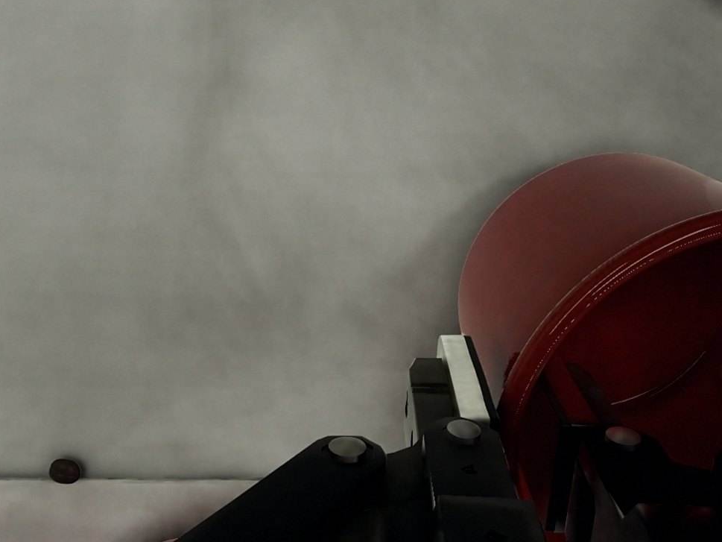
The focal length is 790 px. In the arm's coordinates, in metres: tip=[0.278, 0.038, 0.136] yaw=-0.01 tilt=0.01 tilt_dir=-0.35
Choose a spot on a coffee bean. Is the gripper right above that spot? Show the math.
Coffee bean: pixel (68, 474)
Spot straight below the gripper: (446, 267)
Error right in the image ≈ -0.115 m
Error up in the image ≈ -0.073 m
Image right, in the arm's axes = (cos(yaw), sin(yaw)) = (cos(-0.01), sin(-0.01)) = (1.000, -0.010)
Image up, in the arm's axes = (-sin(yaw), cos(yaw)) = (0.010, 1.000)
Move = error right × image right + error up × image up = -0.115 × (1.000, -0.010) + (-0.073) × (0.010, 1.000) = (-0.116, -0.072) m
Target = tip + move = (0.278, 0.038) + (-0.116, -0.072) = (0.162, -0.034) m
Length of the move = √((-0.116)² + (-0.072)²) = 0.137 m
Lined up (within 0.02 m)? 0.137 ≥ 0.02, so no
